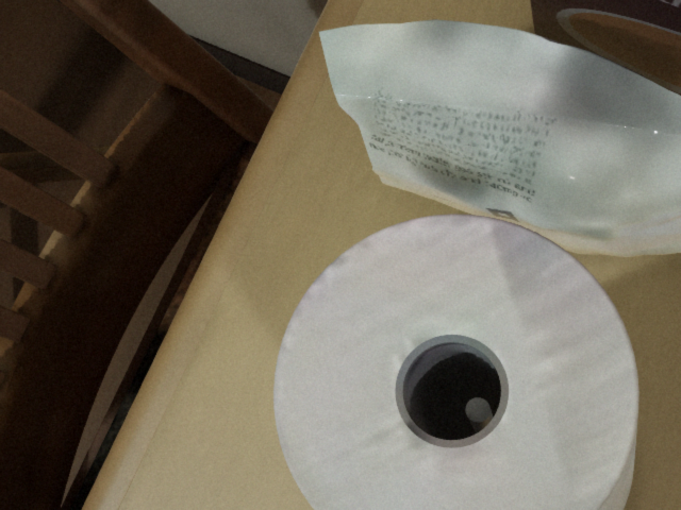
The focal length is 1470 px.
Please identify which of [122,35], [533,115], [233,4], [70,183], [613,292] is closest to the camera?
[533,115]

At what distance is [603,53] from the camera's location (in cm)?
82.7

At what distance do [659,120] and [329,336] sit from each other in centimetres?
21.7

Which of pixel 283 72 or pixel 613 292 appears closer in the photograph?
pixel 613 292

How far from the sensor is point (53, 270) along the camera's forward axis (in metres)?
1.141

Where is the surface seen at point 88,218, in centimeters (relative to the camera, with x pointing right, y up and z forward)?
(-19.6, 2.9, 114.7)

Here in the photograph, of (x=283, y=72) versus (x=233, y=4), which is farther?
(x=283, y=72)

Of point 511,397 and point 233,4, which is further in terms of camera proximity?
point 233,4

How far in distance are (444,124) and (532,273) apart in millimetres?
166

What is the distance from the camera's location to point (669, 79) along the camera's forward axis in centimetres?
81.7

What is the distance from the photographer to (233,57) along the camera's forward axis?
5.442 feet

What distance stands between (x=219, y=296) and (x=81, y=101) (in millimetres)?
947

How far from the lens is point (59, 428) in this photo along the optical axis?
121.7cm

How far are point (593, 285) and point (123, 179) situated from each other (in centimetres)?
64.7

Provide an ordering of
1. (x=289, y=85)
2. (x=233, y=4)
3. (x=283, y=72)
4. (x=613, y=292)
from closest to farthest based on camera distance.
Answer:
1. (x=613, y=292)
2. (x=289, y=85)
3. (x=233, y=4)
4. (x=283, y=72)

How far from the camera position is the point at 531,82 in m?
0.707

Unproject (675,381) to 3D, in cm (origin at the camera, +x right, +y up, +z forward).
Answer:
(18.9, -7.2, 83.2)

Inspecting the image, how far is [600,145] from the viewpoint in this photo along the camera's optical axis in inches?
27.63

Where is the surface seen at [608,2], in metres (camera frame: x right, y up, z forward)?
(0.135, 0.128, 0.744)

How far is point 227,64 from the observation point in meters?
1.711

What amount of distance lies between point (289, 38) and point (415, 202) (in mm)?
605

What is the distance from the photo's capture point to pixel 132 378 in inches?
48.80

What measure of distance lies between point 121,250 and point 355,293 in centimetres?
64.7
